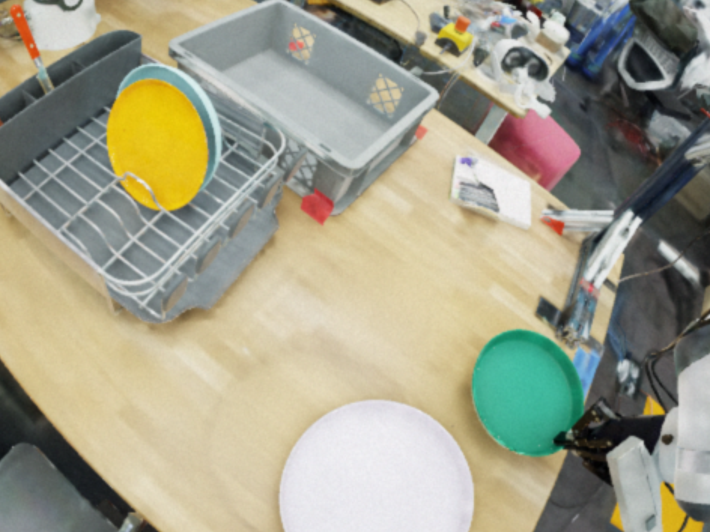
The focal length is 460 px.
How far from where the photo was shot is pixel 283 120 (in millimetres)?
625

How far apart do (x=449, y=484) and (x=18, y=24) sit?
2.752 feet

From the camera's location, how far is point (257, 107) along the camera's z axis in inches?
25.68

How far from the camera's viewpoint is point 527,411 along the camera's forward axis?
582 mm

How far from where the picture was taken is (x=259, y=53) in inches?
34.56

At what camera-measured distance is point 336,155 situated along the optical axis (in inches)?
24.33

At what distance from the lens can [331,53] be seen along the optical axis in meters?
0.829

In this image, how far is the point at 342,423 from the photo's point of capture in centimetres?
55.1

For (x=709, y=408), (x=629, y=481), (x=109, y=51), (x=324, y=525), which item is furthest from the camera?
(x=109, y=51)

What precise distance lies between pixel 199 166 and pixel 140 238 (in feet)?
0.427

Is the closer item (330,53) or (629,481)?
(629,481)

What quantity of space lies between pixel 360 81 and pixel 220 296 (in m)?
0.511

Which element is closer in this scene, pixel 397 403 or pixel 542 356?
pixel 397 403

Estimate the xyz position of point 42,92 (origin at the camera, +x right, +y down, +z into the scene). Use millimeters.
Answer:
(-451, -248, 527)

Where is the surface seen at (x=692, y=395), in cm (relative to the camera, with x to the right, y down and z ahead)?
(27.6, 10.9, 29.8)

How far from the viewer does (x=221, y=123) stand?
657 mm

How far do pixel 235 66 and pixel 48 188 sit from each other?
1.502ft

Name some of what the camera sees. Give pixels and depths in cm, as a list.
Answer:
- yellow-orange plate [143, 145]: 55.2 cm
- cutlery caddy [36, 120]: 49.5 cm
- green plate [521, 385]: 60.2 cm
- grey plastic bin [291, 98]: 83.3 cm
- light purple plate [385, 468]: 53.5 cm
